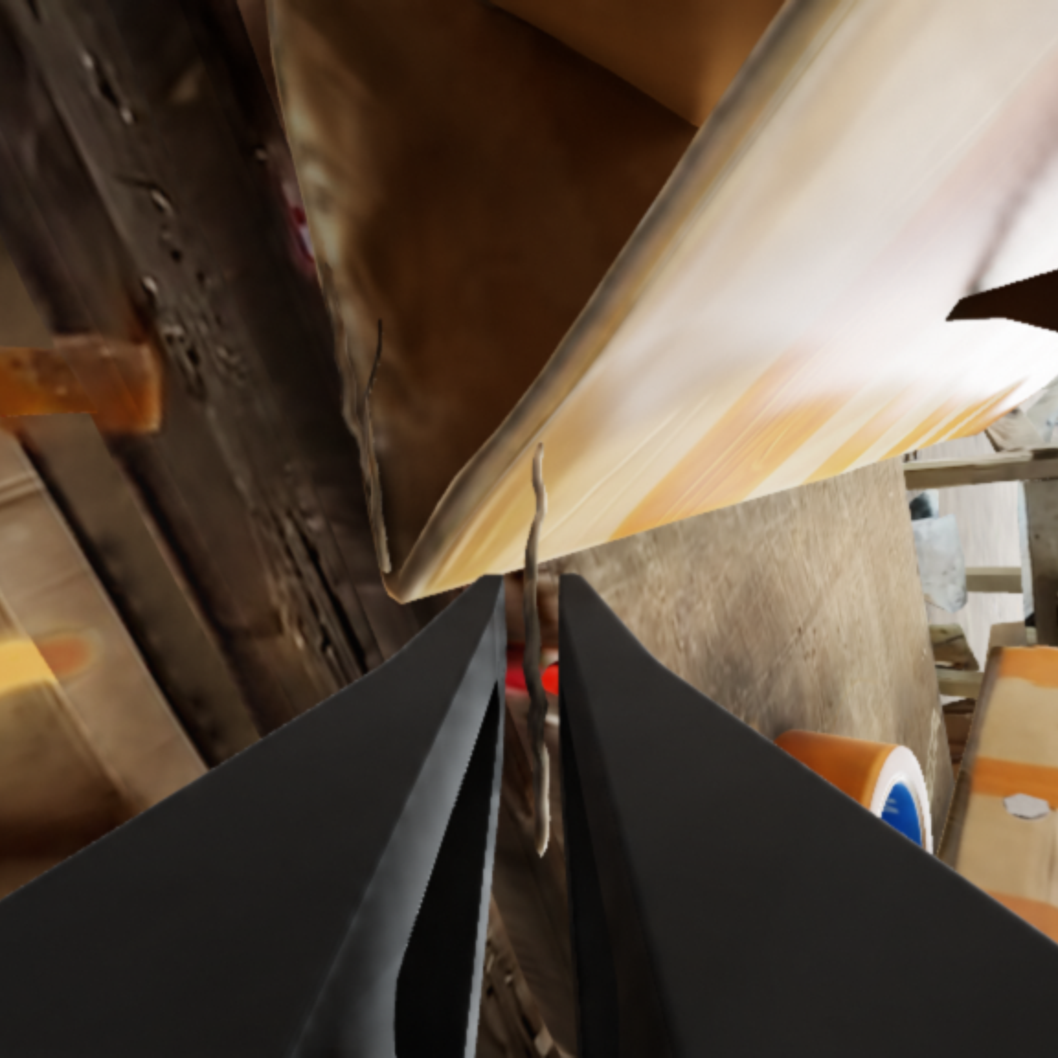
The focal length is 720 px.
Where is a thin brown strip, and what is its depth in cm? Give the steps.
Pixel: (535, 691)
Endpoints: (533, 457), (536, 850)
Size in pixels = √((536 - 533)² + (850 - 457)²) = 393 px
Physical size ≈ 5.2 cm
Depth = focal length × physical size / size in pixels = 720 × 5.2 / 393 = 9.5 cm
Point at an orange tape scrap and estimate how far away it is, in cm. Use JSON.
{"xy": [43, 384], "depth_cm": 21.5}
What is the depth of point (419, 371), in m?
0.145
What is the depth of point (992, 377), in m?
0.366
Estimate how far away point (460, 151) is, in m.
0.164
